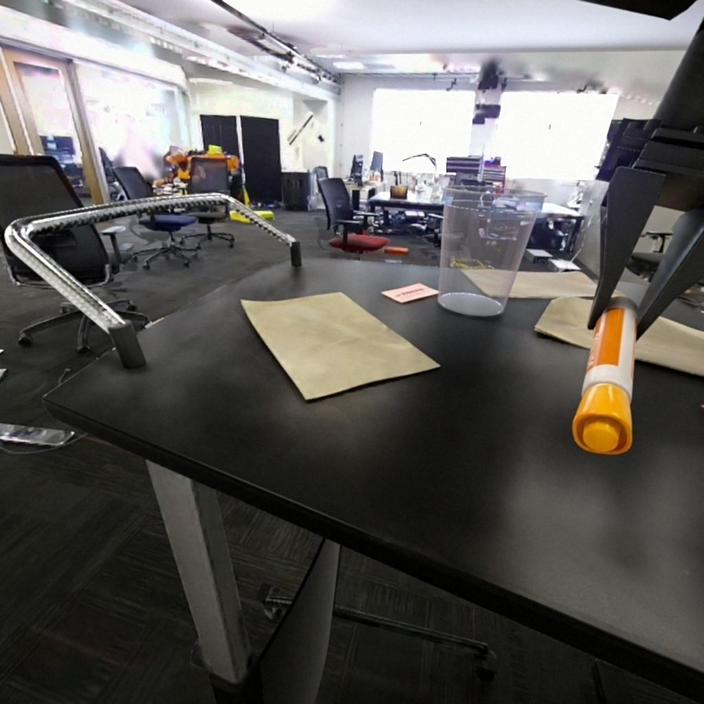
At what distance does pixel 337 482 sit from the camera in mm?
174

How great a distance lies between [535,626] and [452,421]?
0.102 metres

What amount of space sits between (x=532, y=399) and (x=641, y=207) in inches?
4.76

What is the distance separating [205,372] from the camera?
252 millimetres

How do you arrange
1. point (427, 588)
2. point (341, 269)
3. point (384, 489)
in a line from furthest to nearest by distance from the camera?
point (427, 588)
point (341, 269)
point (384, 489)

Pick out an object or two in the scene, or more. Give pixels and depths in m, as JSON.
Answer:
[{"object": "pink packet", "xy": [408, 291], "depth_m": 0.415}, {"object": "beige napkin", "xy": [344, 347], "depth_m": 0.290}, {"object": "marker", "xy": [617, 332], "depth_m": 0.173}, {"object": "clear plastic cup", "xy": [474, 241], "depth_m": 0.325}]

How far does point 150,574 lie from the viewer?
109.8 centimetres

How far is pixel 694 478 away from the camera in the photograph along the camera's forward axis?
18.7cm

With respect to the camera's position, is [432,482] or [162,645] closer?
[432,482]

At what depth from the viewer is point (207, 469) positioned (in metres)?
0.178

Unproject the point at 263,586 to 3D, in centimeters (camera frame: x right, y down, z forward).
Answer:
(-23.4, 62.0, 98.1)

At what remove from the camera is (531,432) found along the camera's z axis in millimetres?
212

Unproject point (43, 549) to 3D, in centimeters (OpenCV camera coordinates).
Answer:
(-95.5, 61.2, 114.7)

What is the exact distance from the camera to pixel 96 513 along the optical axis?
1.268 meters

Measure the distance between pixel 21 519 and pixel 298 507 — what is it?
1.599 m

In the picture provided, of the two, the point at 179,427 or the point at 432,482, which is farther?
the point at 179,427

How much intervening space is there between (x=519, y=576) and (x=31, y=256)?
0.325 metres

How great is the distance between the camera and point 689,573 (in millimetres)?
142
